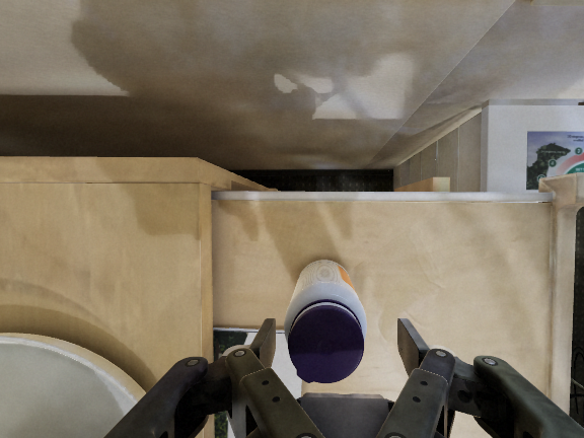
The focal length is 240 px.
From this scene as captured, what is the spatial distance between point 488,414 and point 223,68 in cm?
31.4

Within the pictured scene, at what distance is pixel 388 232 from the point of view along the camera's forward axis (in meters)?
0.214

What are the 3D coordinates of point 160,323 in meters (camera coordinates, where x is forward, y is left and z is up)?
(0.206, 0.099, -0.082)

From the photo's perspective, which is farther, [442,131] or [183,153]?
[183,153]

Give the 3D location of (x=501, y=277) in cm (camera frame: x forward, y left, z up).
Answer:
(20.0, -20.0, -5.6)

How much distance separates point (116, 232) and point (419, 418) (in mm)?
227

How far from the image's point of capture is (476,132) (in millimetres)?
301

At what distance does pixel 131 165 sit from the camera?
0.203 metres

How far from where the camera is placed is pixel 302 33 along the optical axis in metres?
0.192

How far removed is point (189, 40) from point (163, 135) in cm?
30.4

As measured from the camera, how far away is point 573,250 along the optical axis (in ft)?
0.612

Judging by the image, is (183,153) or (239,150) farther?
(183,153)

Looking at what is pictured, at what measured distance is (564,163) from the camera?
0.259m

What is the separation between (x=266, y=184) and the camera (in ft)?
3.068

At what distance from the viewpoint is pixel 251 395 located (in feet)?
0.271

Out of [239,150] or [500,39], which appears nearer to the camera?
[500,39]

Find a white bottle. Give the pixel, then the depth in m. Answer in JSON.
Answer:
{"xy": [307, 295], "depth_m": 0.137}

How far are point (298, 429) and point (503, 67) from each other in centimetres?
33.0
